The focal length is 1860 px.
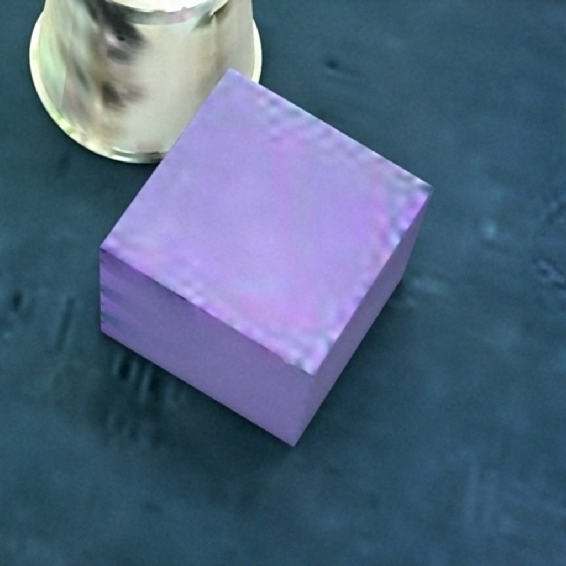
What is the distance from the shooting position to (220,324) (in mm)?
533

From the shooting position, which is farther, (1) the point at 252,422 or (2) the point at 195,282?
(1) the point at 252,422

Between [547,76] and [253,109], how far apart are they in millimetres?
137

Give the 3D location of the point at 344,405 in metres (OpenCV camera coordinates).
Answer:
(0.020, 0.039, 0.596)

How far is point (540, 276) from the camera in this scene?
0.618 m

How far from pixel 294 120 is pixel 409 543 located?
13.6 cm

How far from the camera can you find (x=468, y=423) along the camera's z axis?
597 millimetres

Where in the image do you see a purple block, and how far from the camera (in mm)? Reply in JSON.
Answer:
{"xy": [279, 237], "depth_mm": 541}

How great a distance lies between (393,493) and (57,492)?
0.345ft

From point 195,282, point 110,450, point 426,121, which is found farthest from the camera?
point 426,121

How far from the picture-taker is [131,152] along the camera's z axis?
24.41 inches

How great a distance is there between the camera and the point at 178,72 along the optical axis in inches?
22.96

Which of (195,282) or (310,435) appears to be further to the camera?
(310,435)

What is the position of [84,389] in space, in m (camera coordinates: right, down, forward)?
(-0.063, 0.034, 0.591)

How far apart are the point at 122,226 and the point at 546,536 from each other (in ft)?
0.548

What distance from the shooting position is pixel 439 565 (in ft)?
1.897

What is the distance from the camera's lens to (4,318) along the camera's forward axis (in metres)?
0.598

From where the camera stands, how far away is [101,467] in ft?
1.909
